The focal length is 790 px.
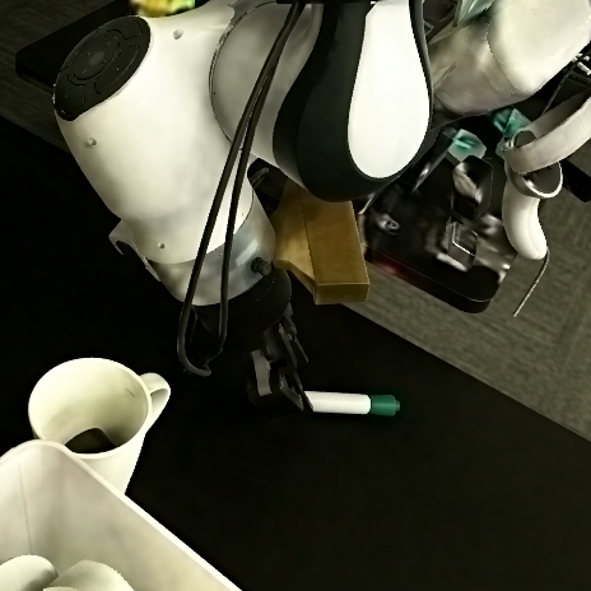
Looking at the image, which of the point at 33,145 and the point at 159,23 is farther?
the point at 33,145

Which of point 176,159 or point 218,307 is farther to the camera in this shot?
point 218,307

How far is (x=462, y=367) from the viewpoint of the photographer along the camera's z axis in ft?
5.852

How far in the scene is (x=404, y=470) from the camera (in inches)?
26.97

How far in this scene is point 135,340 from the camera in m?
0.718

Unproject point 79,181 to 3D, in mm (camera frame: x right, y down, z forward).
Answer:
(-232, -123, 847)

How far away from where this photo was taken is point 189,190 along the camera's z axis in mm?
471

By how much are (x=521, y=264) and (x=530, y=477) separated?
1.436 meters

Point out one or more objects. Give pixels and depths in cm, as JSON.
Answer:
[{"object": "vr controller", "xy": [534, 158], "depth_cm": 70.3}, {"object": "white vr headset", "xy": [498, 70], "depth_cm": 68.8}, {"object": "green-capped white marker", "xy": [341, 401], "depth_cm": 69.8}]

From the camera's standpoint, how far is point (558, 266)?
82.61 inches

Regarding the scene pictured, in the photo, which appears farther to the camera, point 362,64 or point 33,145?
point 33,145

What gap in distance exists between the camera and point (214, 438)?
26.22 inches

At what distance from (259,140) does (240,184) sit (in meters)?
0.041

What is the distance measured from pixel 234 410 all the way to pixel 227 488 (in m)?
0.076

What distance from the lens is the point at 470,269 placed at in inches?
31.91

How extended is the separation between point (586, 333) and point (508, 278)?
0.227 m

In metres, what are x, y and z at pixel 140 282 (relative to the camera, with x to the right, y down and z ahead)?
(-0.150, -0.013, 0.768)

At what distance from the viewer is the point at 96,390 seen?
0.581 metres
